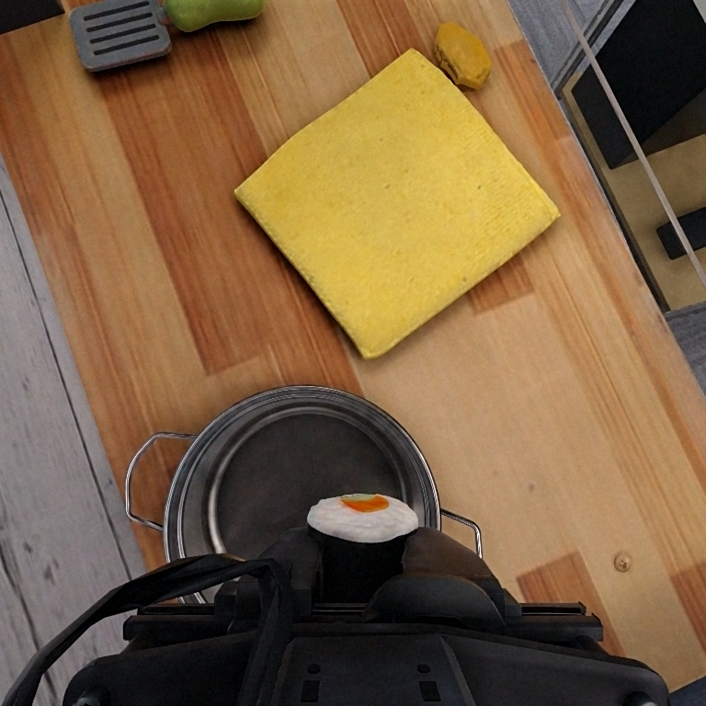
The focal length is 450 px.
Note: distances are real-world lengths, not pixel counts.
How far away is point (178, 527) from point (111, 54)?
208 mm

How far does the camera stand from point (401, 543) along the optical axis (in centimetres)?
12.3

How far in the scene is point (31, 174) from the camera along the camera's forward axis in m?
0.206

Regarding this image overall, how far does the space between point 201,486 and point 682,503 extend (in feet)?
0.673

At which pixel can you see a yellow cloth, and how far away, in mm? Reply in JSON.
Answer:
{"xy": [391, 251], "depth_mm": 196}

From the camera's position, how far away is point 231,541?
0.186 meters

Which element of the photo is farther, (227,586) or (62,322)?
(62,322)

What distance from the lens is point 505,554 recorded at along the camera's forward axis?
0.624ft

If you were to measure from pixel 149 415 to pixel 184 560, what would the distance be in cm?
15.4

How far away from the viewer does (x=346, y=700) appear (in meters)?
0.060

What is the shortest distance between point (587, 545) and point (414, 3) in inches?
10.46

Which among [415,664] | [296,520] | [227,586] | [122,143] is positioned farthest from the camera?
[122,143]

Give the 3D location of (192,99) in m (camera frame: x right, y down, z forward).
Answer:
(-0.076, -0.120, 0.212)

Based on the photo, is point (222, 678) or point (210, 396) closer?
point (222, 678)

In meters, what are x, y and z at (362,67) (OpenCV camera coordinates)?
(0.005, -0.138, 0.216)

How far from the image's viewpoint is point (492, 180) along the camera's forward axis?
201mm

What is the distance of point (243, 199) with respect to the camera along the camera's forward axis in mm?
198

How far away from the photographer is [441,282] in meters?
0.195
